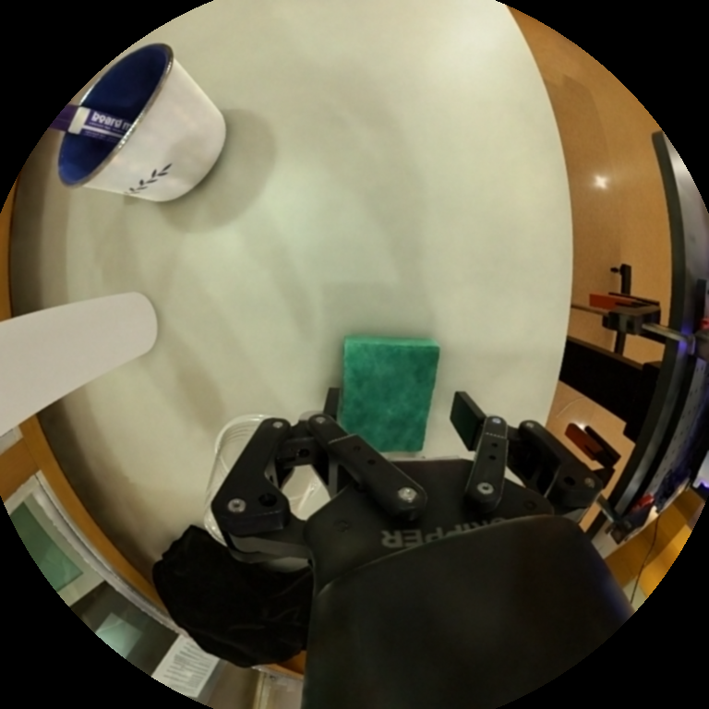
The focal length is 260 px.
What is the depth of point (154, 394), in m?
0.187
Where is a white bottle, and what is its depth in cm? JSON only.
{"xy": [97, 330], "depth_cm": 10.4}
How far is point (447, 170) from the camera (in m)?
0.140
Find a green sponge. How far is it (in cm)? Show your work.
Location: (388, 366)
Edge pixels: (343, 392), (432, 396)
Span in the image = √((432 − 343)² + (396 − 392)²) = 89 px
True span ≈ 5.7 cm
Depth = focal length × true span / span in the image = 260 × 5.7 / 89 = 16.7 cm
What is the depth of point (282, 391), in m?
0.185
